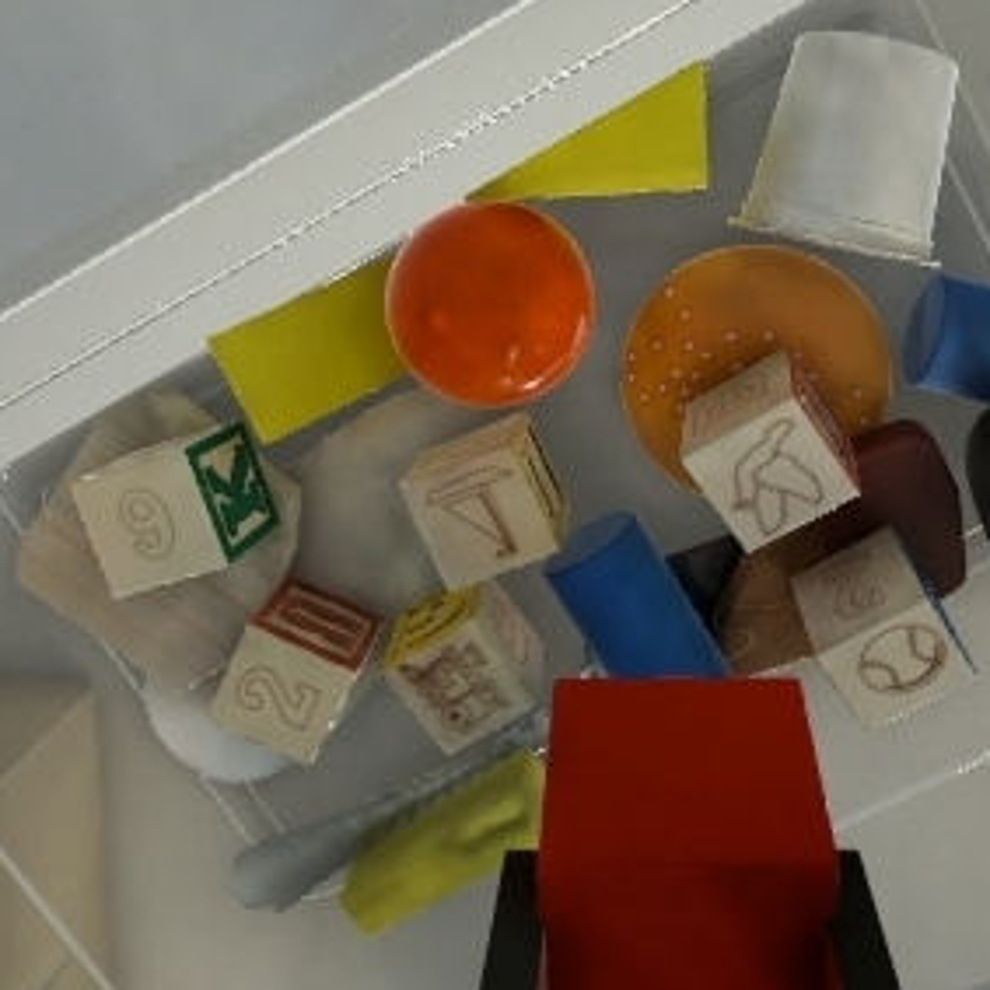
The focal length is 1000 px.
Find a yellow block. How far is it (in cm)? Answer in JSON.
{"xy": [323, 365], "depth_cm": 24.8}
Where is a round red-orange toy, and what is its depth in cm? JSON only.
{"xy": [522, 309], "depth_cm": 21.7}
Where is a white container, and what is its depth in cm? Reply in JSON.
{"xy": [820, 187], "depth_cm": 21.6}
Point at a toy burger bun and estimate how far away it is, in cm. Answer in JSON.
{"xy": [697, 327], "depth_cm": 25.1}
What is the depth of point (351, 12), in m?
0.26
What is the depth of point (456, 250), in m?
0.22
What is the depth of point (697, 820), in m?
0.14
